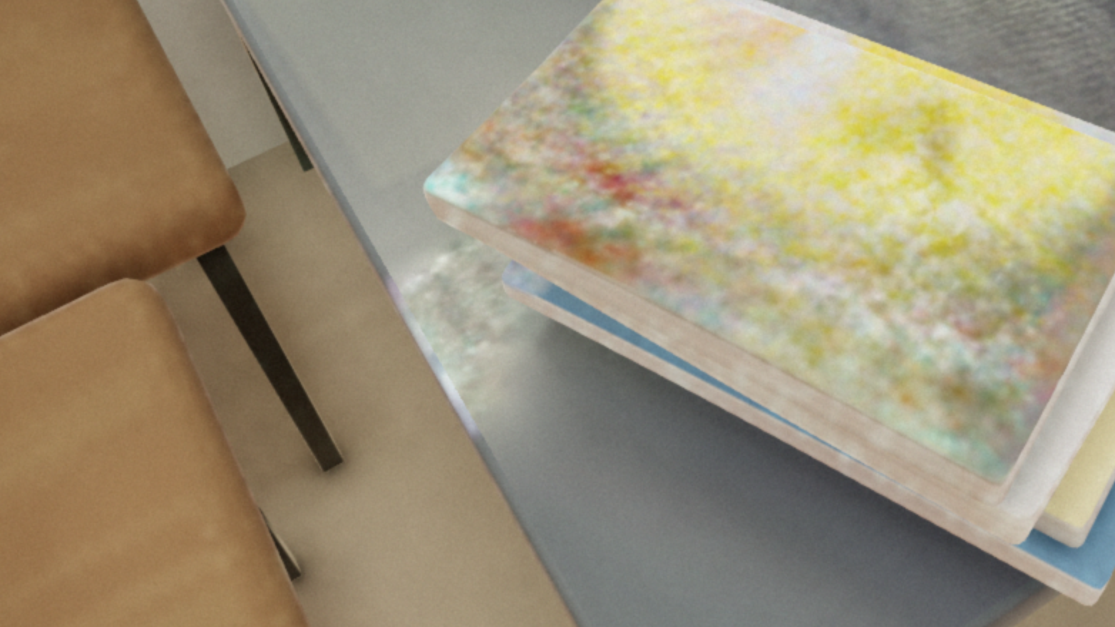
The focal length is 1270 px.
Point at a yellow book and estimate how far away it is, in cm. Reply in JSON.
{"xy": [876, 254], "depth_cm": 37.6}
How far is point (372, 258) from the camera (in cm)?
54.2
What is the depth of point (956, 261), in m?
0.37
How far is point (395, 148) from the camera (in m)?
0.58
